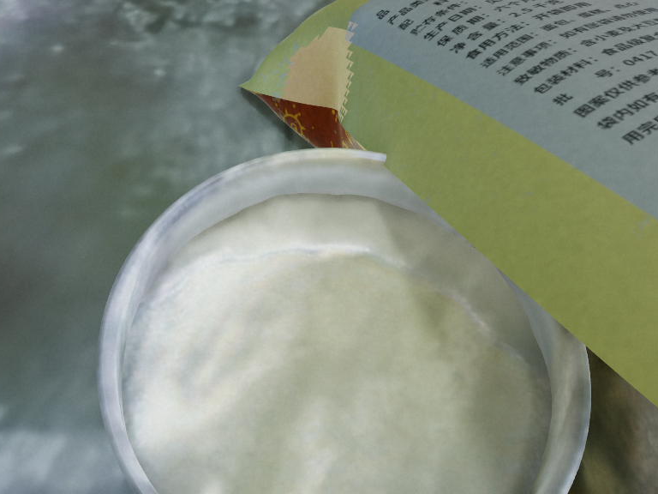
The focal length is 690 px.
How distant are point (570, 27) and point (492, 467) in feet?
0.50

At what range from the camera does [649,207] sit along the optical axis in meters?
0.17

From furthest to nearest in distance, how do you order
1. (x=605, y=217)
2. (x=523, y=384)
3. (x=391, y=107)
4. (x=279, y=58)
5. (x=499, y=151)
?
(x=279, y=58)
(x=391, y=107)
(x=523, y=384)
(x=499, y=151)
(x=605, y=217)

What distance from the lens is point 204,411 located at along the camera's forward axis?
231 millimetres

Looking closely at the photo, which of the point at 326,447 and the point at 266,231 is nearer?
the point at 326,447

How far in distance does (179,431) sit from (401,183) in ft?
0.41

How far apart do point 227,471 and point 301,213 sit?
10.4cm

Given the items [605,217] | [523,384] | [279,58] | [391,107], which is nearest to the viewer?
[605,217]

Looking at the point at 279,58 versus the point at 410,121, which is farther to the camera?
the point at 279,58

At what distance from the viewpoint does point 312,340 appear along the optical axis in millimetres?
249

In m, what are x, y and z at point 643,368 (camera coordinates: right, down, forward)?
(0.065, 0.025, 0.148)

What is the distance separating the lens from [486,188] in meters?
0.21

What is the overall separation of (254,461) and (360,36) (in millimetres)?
185

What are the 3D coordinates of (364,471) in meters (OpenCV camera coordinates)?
(0.011, 0.073, 0.225)

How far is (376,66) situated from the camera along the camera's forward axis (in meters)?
0.29

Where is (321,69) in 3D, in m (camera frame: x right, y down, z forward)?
(-0.004, -0.088, 0.342)

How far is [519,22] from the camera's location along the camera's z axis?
0.25 metres

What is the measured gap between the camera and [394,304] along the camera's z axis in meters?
0.26

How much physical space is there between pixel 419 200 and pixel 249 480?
0.12 metres

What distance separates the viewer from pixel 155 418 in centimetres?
22.5

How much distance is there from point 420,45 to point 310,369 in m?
0.13

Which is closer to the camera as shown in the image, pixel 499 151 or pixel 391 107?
pixel 499 151

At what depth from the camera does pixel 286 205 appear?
0.28 meters
